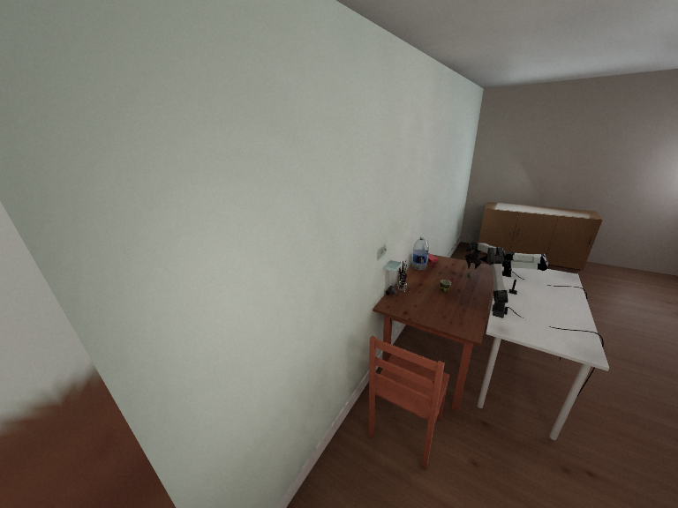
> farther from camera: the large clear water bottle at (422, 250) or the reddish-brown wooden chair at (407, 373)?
large clear water bottle
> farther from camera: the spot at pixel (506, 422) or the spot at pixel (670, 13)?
spot at pixel (506, 422)
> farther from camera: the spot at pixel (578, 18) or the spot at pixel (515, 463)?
spot at pixel (515, 463)
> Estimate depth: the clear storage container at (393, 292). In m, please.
2.18
